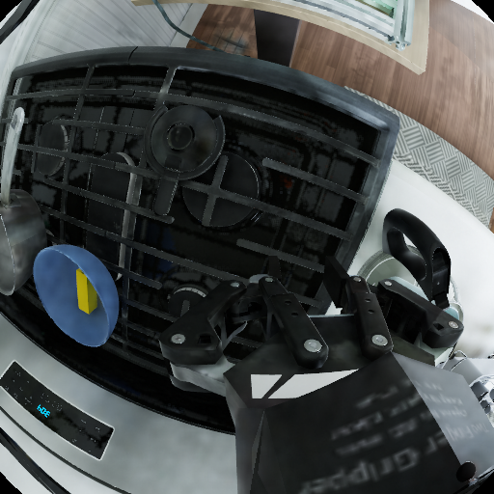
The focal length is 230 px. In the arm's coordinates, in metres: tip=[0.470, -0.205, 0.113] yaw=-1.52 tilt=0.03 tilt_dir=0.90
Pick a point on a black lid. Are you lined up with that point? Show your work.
Black lid: at (198, 138)
Going straight down, the gripper lands at: (283, 222)
Gap right in the picture ≈ -0.104 m
Gap up in the picture ≈ 0.111 m
Picture right, in the arm's axes = (cos(yaw), sin(yaw)) = (cos(-1.52), sin(-1.52)) = (0.051, -0.999)
Picture up, in the arm's axes = (-sin(yaw), cos(yaw)) = (0.999, 0.051)
Move = gap right · picture right + gap up · picture up = -0.104 · (0.051, -0.999) + 0.111 · (0.999, 0.051) = (0.106, 0.110) m
New position = tip + move = (0.470, -0.205) + (0.106, 0.110) = (0.576, -0.095) m
Length of the move = √(0.106² + 0.110²) = 0.153 m
Lined up (within 0.02 m)? 0.153 ≥ 0.02, so no
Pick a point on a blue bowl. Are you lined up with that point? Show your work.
Blue bowl: at (68, 315)
Going straight down, the gripper lands at: (283, 222)
Gap right in the picture ≈ -0.365 m
Gap up in the picture ≈ -0.145 m
Picture right, in the arm's axes = (cos(yaw), sin(yaw)) = (cos(-1.52), sin(-1.52)) = (0.051, -0.999)
Picture up, in the arm's axes = (-sin(yaw), cos(yaw)) = (0.999, 0.051)
Move = gap right · picture right + gap up · picture up = -0.365 · (0.051, -0.999) + (-0.145) · (0.999, 0.051) = (-0.163, 0.357) m
New position = tip + move = (0.470, -0.205) + (-0.163, 0.357) = (0.307, 0.152) m
Length of the move = √((-0.163)² + 0.357²) = 0.392 m
Lined up (within 0.02 m)? 0.392 ≥ 0.02, so no
